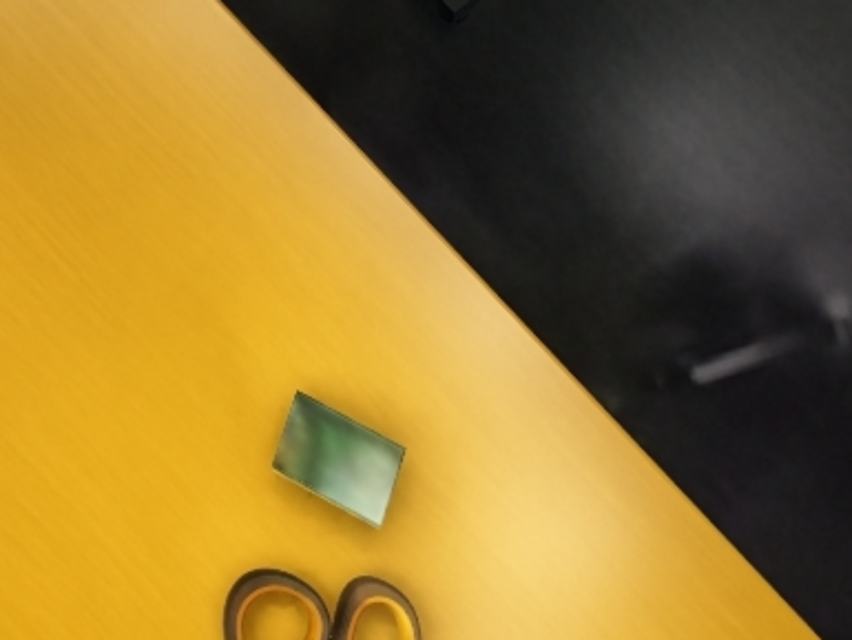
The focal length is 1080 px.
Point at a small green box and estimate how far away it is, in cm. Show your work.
Position in the image: (326, 441)
Opposite edges: (283, 430), (393, 489)
Apparent span = sqrt((393 - 283)**2 + (489 - 430)**2) = 125 px
True span ~ 5.0 cm
Depth = focal length * true span / apparent span = 1080 * 5.0 / 125 = 43.2 cm
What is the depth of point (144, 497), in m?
0.459
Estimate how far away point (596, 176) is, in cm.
150.6
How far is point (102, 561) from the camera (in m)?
0.456
